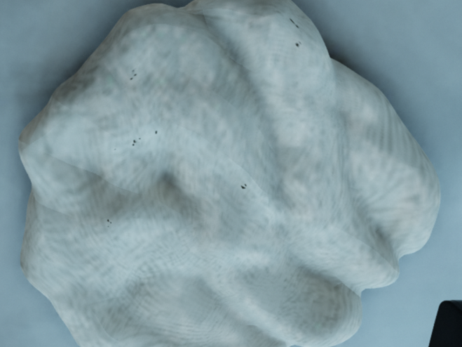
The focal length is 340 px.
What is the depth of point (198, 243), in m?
0.134
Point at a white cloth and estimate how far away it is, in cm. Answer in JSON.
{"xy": [198, 208], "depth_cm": 13.2}
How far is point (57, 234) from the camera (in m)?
0.130
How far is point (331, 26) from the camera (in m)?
0.144
